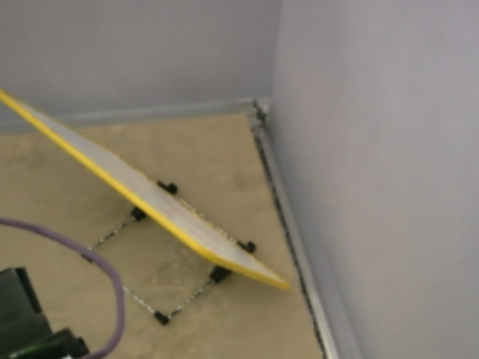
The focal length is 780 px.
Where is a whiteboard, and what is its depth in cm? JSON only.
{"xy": [216, 257], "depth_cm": 76.1}
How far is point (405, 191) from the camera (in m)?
0.780
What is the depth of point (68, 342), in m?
0.579
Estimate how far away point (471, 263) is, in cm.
65.7
